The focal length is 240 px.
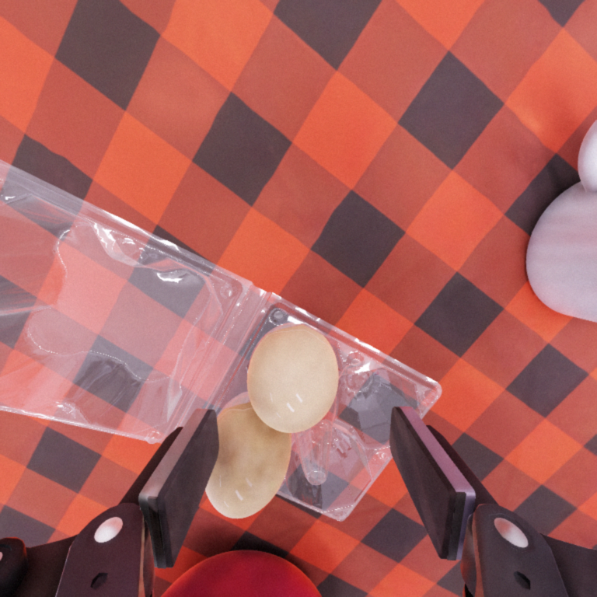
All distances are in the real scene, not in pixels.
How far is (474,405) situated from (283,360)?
153mm

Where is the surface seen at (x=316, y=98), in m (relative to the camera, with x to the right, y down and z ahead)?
(0.010, -0.106, 0.126)

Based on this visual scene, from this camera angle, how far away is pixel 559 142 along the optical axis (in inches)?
5.17

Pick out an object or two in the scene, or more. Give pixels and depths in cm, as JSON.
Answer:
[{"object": "egg", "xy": [292, 404], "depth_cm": 8.9}]

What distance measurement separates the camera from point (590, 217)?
0.113 m

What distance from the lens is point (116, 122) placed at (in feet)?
0.417

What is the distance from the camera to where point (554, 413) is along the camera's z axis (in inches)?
6.56

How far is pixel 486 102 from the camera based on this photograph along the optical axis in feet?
0.417

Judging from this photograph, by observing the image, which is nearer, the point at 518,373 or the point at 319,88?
the point at 319,88

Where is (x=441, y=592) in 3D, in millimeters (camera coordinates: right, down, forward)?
(121, 248, 201)

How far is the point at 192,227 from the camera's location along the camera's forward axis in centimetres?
13.9

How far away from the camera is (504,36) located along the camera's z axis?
0.121m

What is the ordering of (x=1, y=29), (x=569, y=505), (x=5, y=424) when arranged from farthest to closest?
(x=569, y=505) > (x=5, y=424) > (x=1, y=29)

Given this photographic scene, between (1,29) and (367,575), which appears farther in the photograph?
(367,575)

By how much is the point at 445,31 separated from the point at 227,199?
0.140 metres

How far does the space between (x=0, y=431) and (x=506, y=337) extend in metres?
0.347

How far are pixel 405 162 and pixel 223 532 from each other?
0.288 metres

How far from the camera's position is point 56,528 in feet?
0.600
